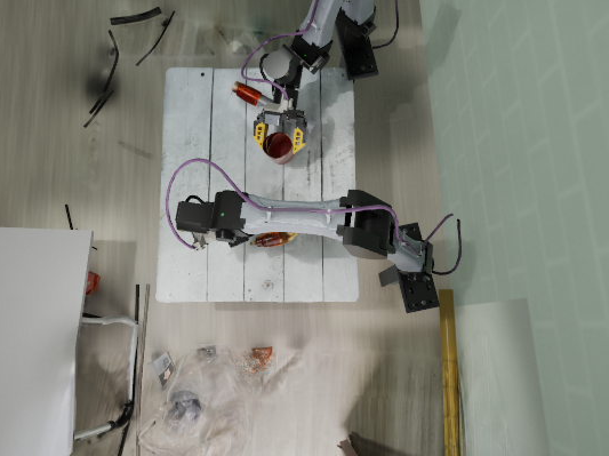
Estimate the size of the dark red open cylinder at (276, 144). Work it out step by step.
Actual size ≈ 8.2 cm
Edge pixels: (268, 136), (291, 159)
Size in the image = √((291 - 268)² + (159 - 136)²) = 33 px
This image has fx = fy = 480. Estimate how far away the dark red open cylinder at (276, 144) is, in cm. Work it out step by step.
Depth = focal length · actual size / size in the image = 480 · 8.2 / 33 = 119.3 cm
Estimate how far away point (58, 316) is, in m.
1.199
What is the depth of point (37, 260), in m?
1.228
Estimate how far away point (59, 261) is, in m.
1.229
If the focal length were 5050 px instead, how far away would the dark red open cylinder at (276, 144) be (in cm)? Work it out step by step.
Depth = focal length · actual size / size in the image = 5050 · 8.2 / 33 = 1254.8 cm
